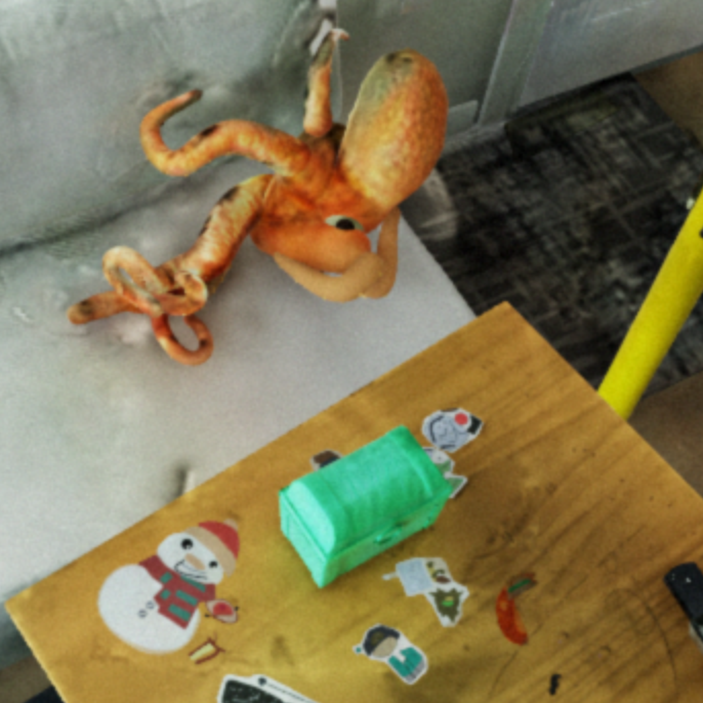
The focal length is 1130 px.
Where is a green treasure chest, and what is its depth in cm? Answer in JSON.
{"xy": [365, 503], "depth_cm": 96.9}
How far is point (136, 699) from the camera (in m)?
0.948
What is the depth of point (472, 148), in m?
2.674
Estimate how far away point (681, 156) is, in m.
2.732
